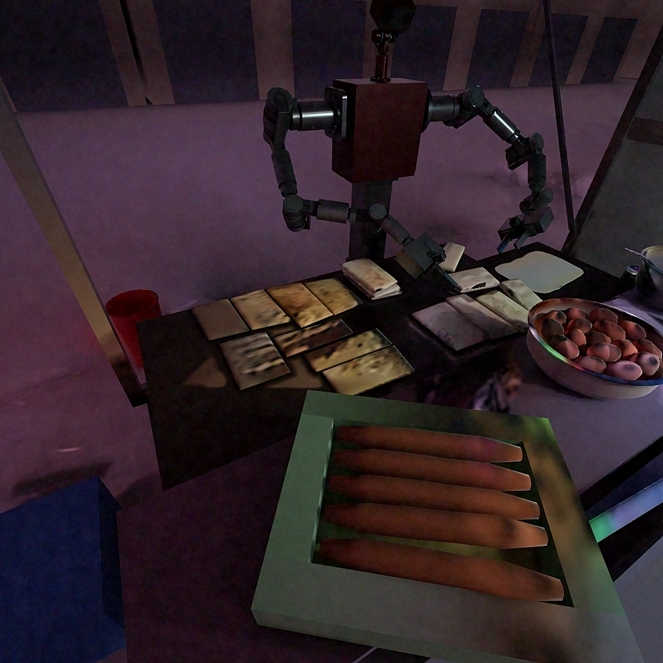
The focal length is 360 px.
The grey-brown packet near (215, 318) — depth in cm?
90.6
the depth at the white packet near (474, 283) in cm?
103.7
At what distance from the camera does the green rectangular tray near (430, 542) appear in cm?
46.6
Can you tell how far the point at (456, 446) is from the camera in cm?
50.7
